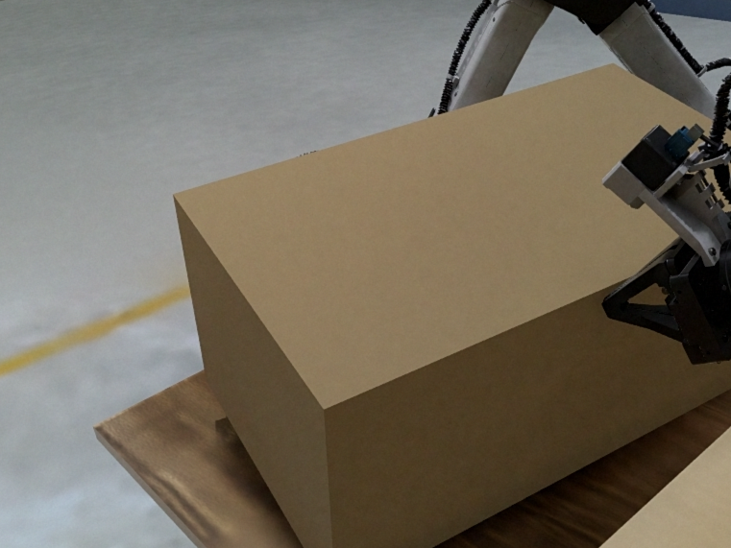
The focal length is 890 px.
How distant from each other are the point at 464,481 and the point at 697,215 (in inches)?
10.84

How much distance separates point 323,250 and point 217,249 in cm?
8.1

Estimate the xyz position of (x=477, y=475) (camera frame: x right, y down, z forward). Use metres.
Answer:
(0.089, 0.159, 0.704)

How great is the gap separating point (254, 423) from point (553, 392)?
25.1 cm

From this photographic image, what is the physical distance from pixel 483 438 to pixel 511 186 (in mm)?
214

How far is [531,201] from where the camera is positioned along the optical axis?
73.2 cm

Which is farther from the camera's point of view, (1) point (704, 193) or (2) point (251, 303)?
(2) point (251, 303)

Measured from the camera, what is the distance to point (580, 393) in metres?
0.71

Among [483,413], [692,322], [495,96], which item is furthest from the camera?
[495,96]

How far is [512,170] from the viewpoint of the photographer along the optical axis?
76.8 cm

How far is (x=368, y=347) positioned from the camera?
23.70 inches

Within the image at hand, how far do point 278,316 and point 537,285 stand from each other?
0.622 feet

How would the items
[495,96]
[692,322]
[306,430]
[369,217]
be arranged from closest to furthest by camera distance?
[692,322]
[306,430]
[369,217]
[495,96]

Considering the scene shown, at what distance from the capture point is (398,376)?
0.58m

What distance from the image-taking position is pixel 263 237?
0.70m

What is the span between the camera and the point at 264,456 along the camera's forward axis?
2.498 ft

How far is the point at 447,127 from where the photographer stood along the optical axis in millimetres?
826

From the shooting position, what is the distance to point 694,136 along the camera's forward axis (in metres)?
0.55

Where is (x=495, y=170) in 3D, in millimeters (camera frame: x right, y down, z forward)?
(113, -90, 768)

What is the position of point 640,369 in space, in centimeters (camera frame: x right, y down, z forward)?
(23.1, 8.1, 74.4)

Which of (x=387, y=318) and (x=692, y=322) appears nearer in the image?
(x=692, y=322)

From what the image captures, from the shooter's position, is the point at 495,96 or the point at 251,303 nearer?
the point at 251,303

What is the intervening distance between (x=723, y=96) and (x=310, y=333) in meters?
0.30
